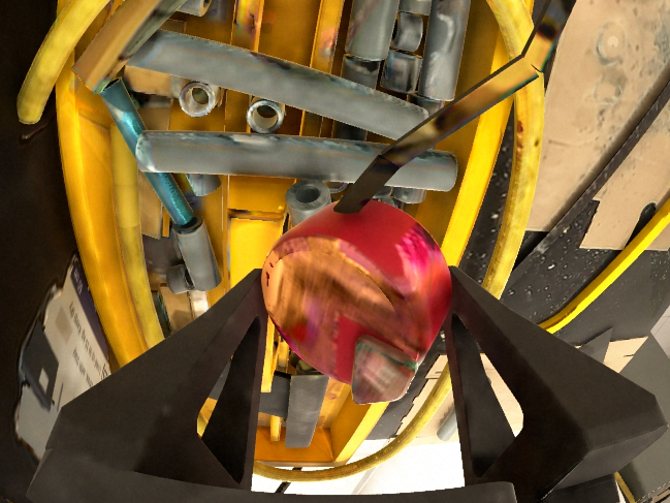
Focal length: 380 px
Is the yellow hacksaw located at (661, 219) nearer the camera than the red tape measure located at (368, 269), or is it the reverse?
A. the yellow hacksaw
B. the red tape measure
B. the red tape measure
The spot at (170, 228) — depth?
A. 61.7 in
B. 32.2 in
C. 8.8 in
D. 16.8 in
C. 8.8 in
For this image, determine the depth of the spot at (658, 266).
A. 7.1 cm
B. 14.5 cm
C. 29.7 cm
C. 29.7 cm
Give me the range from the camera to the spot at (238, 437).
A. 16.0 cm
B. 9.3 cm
B. 9.3 cm
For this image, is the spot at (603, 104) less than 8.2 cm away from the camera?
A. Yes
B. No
B. No
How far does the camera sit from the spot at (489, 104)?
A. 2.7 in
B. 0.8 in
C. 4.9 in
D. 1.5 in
A. 2.7 in
